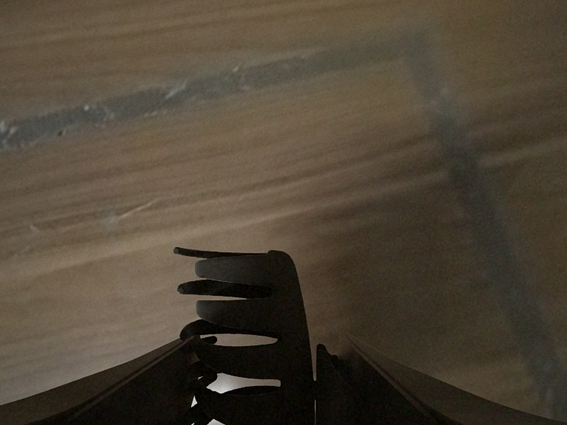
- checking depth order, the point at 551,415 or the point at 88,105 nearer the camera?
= point at 551,415
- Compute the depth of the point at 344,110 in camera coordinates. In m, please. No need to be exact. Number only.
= 0.21
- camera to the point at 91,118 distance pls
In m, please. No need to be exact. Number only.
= 0.21
